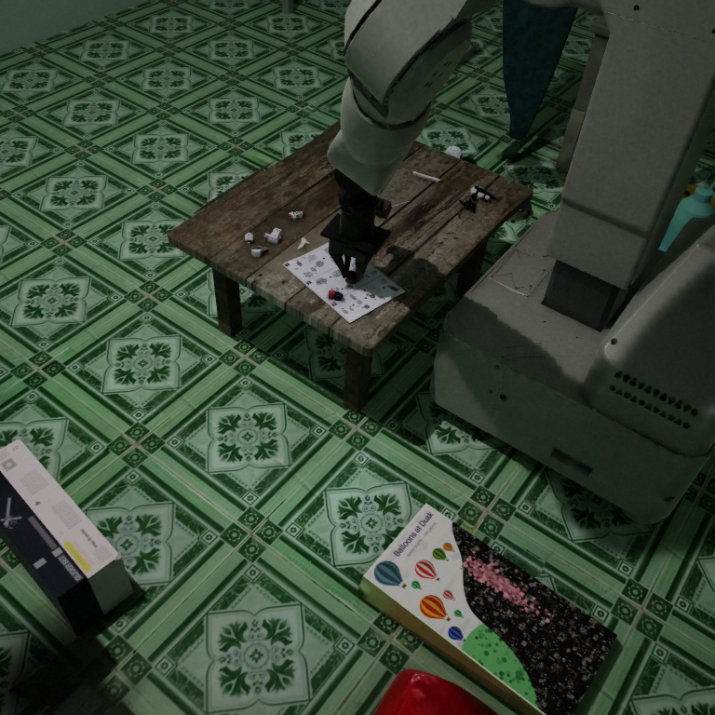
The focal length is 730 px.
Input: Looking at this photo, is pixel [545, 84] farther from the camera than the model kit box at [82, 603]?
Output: Yes.
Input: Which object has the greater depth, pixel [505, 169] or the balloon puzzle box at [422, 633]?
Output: Pixel [505, 169].
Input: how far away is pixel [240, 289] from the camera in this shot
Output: 173 centimeters.
